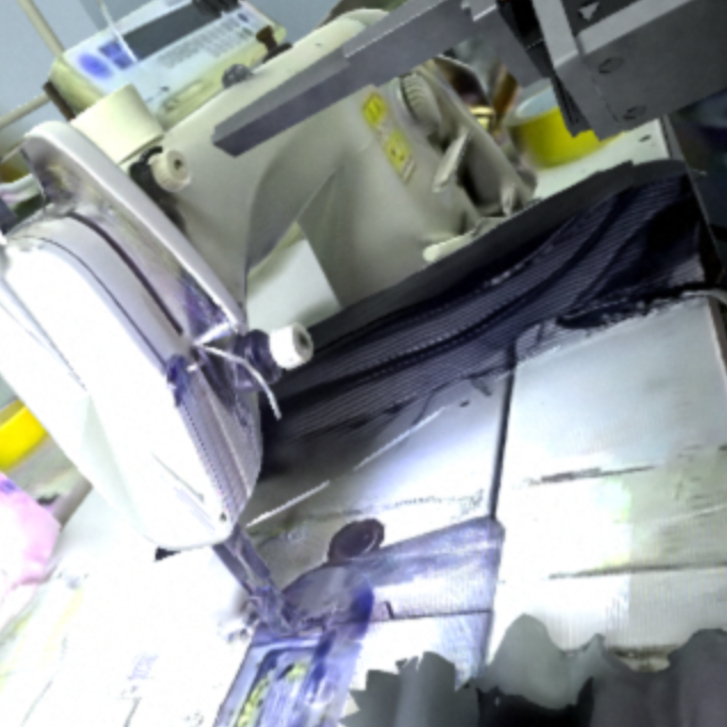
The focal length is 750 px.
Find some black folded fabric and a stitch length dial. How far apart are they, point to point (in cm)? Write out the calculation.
Black folded fabric: at (488, 252), depth ~ 46.8 cm
Stitch length dial: at (410, 90), depth ~ 55.5 cm
Offset across the image ~ 13.8 cm
Depth offset = 55.5 - 46.8 = 8.7 cm
Straight-line distance = sqrt(offset across the image**2 + depth offset**2) = sqrt(13.8**2 + 8.7**2) = 16.3 cm
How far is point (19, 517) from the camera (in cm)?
59.3
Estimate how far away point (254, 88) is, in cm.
43.4
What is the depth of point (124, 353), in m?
0.274
